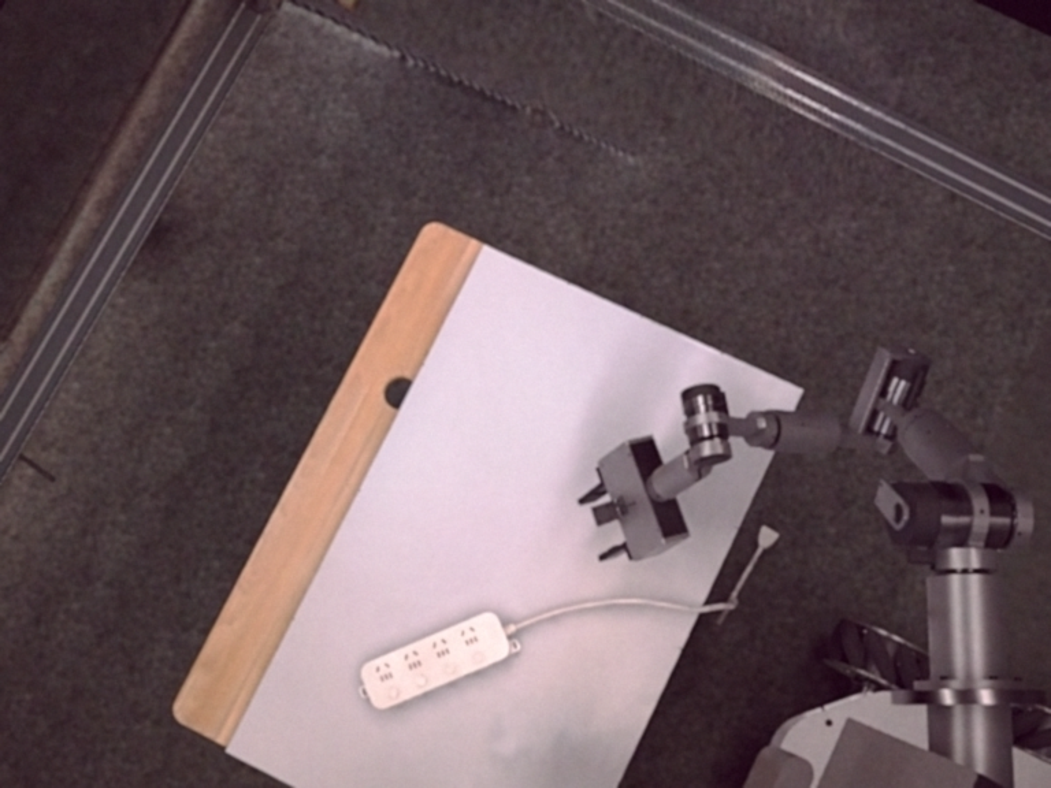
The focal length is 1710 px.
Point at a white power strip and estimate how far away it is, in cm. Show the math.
Location: (426, 657)
Edges: (428, 637), (447, 683)
Size in the image = sqrt((447 - 428)**2 + (683 - 637)**2) = 50 px
Actual size ~ 6.8 cm
Depth = focal length * actual size / size in the image = 1710 * 6.8 / 50 = 232.6 cm
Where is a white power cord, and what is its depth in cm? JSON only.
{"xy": [762, 539], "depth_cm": 298.9}
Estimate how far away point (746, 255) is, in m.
3.11
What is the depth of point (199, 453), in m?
3.08
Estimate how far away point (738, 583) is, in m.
2.92
